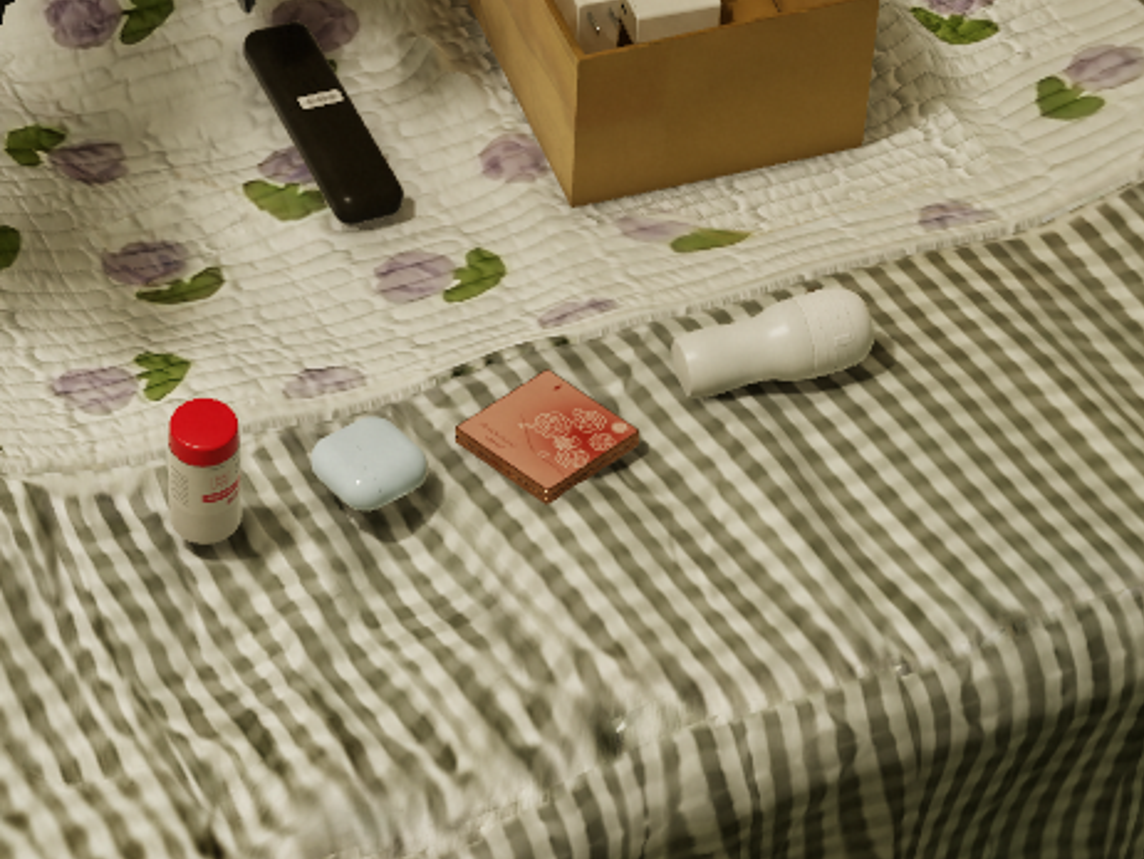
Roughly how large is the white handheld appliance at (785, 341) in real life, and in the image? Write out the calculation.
Real span: about 10.7 cm
Opposite edges: (678, 378), (868, 314)
Span in pixels = sqrt((868 - 678)^2 + (378 - 314)^2) = 200 px
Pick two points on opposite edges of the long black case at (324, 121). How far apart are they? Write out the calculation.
Real span: about 4.1 cm
Opposite edges: (292, 140), (353, 105)
Span in pixels = sqrt((353 - 292)^2 + (140 - 105)^2) = 70 px
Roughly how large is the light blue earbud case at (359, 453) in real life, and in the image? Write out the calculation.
Real span: about 4.9 cm
Opposite edges: (336, 430), (400, 494)
Span in pixels = sqrt((400 - 336)^2 + (494 - 430)^2) = 91 px
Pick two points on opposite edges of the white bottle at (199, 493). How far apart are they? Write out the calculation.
Real span: about 3.6 cm
Opposite edges: (168, 493), (240, 493)
Span in pixels = 240 - 168 = 72 px
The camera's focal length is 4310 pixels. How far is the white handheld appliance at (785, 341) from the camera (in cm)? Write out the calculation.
Depth = focal length * real span / span in pixels = 4310 * 10.7 / 200 = 230.6 cm
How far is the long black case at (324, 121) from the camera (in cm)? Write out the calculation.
Depth = focal length * real span / span in pixels = 4310 * 4.1 / 70 = 252.4 cm
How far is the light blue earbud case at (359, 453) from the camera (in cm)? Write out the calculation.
Depth = focal length * real span / span in pixels = 4310 * 4.9 / 91 = 232.1 cm
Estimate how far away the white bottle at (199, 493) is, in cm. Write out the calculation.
Depth = focal length * real span / span in pixels = 4310 * 3.6 / 72 = 215.5 cm
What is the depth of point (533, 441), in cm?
224.3
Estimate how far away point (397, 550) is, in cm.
222.4
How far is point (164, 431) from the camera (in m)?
2.247
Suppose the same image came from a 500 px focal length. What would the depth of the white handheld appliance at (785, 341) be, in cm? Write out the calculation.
Depth = focal length * real span / span in pixels = 500 * 10.7 / 200 = 26.8 cm
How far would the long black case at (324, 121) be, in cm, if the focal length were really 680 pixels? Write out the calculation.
Depth = focal length * real span / span in pixels = 680 * 4.1 / 70 = 39.8 cm
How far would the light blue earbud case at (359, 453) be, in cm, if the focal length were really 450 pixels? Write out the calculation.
Depth = focal length * real span / span in pixels = 450 * 4.9 / 91 = 24.2 cm
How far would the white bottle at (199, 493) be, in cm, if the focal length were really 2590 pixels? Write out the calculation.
Depth = focal length * real span / span in pixels = 2590 * 3.6 / 72 = 129.5 cm
